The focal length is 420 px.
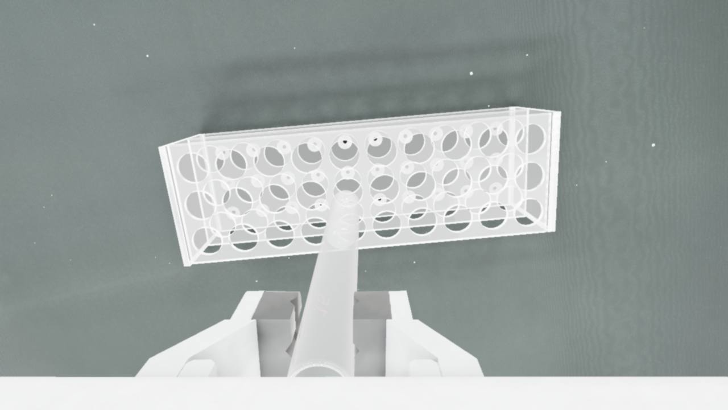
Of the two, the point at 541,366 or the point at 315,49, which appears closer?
the point at 315,49

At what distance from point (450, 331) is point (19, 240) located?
1.238 ft

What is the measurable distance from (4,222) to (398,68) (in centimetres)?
34.2

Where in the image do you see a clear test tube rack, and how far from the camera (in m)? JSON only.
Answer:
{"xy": [265, 196], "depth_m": 0.308}

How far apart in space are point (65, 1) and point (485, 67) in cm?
31.2

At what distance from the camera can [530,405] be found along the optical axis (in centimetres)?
6.1

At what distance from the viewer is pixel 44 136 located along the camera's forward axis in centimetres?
32.7

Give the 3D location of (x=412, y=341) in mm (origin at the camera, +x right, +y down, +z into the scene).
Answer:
(10, 30, 92)

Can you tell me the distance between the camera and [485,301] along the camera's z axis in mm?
383

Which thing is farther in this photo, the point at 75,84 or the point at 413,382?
the point at 75,84

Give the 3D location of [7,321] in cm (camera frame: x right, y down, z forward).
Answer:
(-31.1, 10.2, 36.8)

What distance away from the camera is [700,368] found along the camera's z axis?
0.413 meters

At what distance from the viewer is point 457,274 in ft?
1.228

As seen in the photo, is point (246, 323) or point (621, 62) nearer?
point (246, 323)

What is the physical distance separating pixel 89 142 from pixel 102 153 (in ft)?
0.042

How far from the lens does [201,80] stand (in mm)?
321

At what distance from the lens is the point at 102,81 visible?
1.043 feet

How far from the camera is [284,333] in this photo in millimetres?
102
